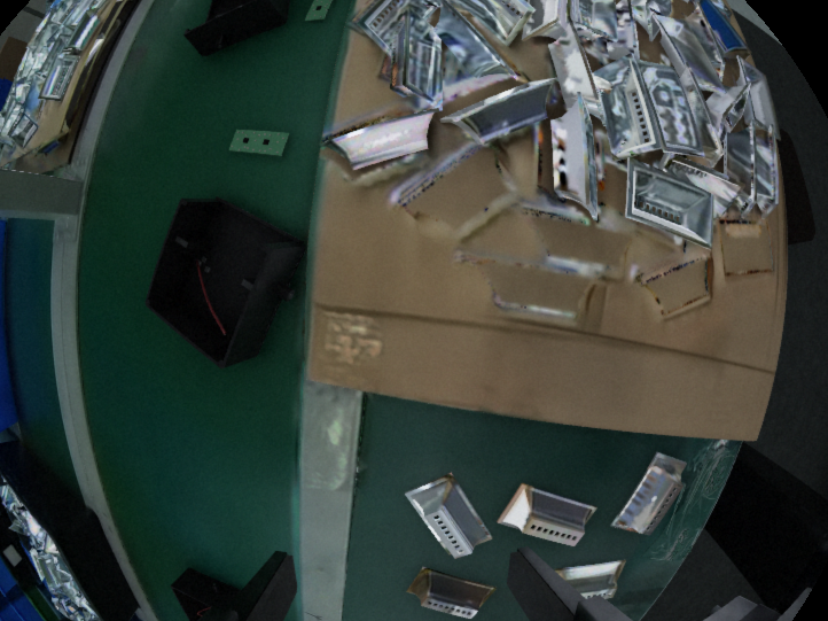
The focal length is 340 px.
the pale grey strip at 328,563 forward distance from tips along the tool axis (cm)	15
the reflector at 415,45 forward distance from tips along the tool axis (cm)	2
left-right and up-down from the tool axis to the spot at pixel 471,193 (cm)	right by 4, then up by 17
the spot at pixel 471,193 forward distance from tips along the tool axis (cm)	5
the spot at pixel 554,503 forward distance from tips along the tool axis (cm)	9
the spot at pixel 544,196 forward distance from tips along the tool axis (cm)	4
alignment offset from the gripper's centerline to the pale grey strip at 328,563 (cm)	left by 5, then down by 8
